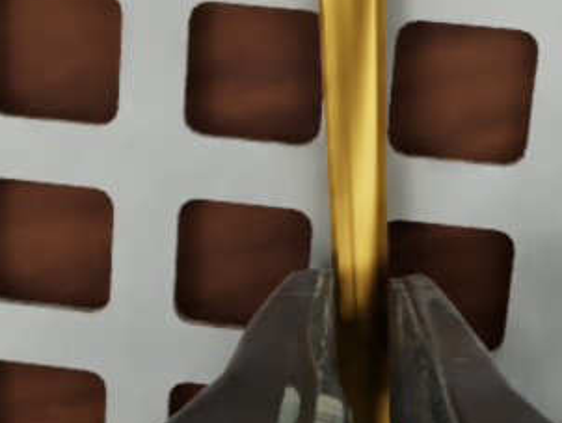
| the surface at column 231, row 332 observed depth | 15.7 centimetres. |
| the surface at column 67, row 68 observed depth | 15.5 centimetres. |
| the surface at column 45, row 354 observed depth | 16.1 centimetres. |
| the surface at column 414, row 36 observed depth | 14.9 centimetres. |
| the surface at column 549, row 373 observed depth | 15.3 centimetres. |
